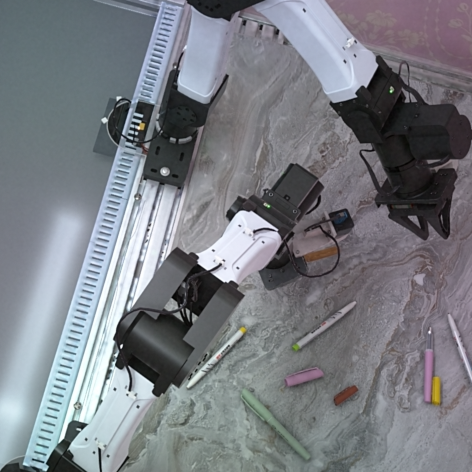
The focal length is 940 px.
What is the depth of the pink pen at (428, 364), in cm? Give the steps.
True span ≈ 12.7 cm
Endpoints: (428, 402), (429, 323)
Apparent span = √((429 - 428)² + (402 - 323)²) = 79 px
Distance = focal length · true span / apparent span = 940 · 12.7 / 79 = 151.1 cm
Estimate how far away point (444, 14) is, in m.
1.570
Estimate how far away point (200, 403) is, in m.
1.385
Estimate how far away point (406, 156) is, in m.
1.254
